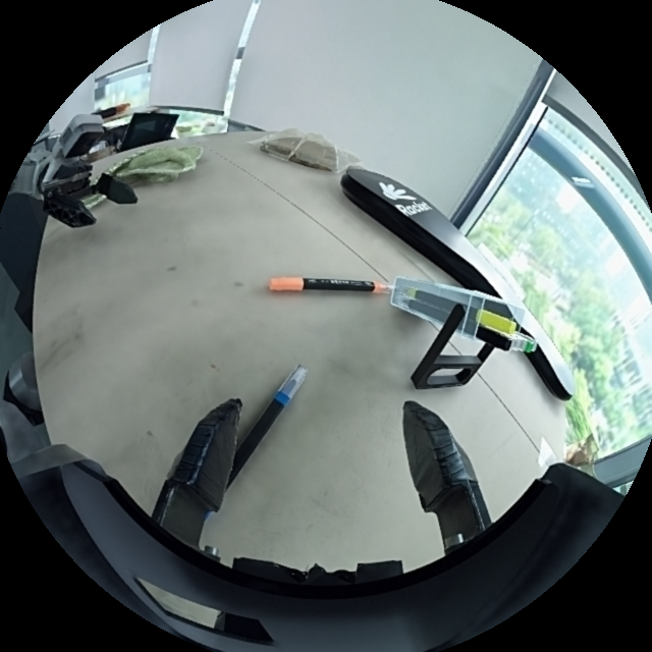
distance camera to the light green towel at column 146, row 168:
10.3 inches
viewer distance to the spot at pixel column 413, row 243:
14.4 inches
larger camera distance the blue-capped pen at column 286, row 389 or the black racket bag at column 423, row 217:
the black racket bag
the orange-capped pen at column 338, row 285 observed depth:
9.7 inches
